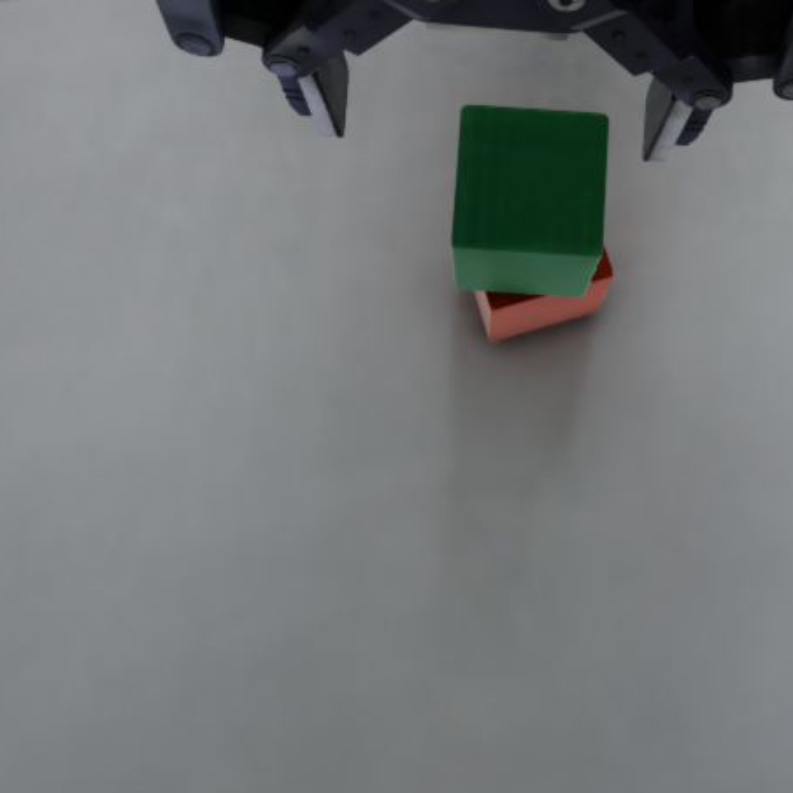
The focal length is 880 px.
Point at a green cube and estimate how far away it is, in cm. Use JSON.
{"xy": [525, 178], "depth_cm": 28.7}
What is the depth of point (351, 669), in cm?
36.1
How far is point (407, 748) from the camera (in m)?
0.357
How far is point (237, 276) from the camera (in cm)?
38.4
